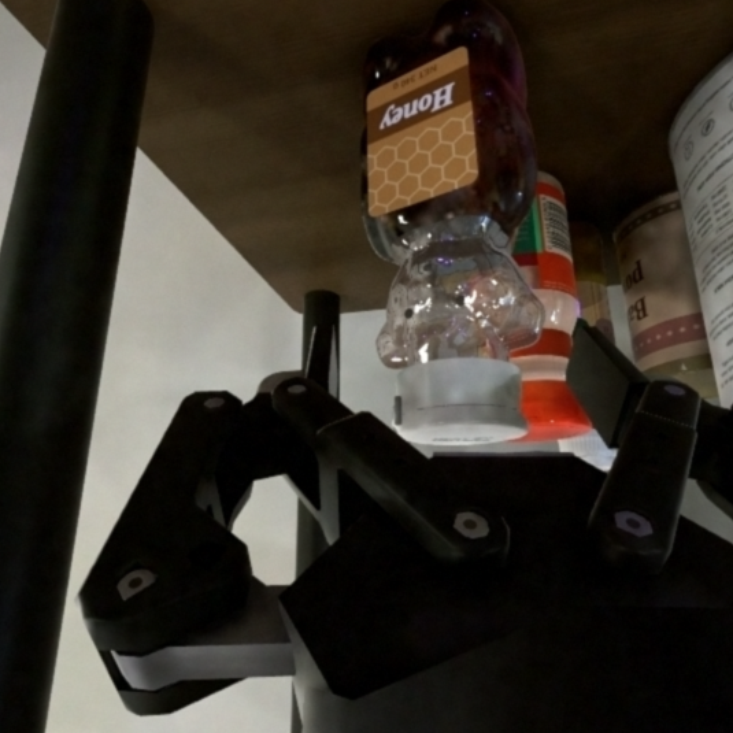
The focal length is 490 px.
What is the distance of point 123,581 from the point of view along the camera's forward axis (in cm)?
7.0

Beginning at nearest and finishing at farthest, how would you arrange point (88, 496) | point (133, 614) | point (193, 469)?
point (133, 614) < point (193, 469) < point (88, 496)

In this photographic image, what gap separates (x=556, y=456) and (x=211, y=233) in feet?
1.908

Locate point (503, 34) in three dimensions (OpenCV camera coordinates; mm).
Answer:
(46, -110, 166)

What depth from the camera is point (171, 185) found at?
64.0cm

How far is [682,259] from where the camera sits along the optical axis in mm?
249

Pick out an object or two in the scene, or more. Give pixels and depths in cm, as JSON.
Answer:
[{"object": "honey bottle", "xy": [422, 89], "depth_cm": 16.6}]

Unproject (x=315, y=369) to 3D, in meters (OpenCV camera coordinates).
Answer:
(-0.013, 0.001, 0.130)

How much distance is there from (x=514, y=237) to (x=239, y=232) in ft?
0.629

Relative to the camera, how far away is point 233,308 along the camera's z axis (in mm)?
567

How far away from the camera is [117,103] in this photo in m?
0.157

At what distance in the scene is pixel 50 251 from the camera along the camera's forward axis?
0.134 meters

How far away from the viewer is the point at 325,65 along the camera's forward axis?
0.197 meters

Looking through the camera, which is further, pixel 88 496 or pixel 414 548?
pixel 88 496

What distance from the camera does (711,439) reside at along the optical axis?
0.372 ft

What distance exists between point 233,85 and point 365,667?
218 millimetres

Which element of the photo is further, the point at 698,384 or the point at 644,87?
the point at 698,384
